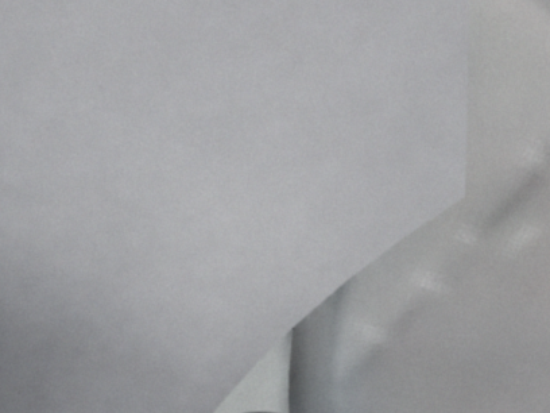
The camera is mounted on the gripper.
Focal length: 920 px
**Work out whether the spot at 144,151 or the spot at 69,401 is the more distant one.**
the spot at 69,401

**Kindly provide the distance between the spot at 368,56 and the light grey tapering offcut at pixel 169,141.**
2.3 cm

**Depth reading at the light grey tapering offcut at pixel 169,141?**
10.0 cm

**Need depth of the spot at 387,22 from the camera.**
9.3 cm

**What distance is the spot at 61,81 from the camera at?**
9.6 cm

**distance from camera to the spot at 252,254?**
11.0 cm

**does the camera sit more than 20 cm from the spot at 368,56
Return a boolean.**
false

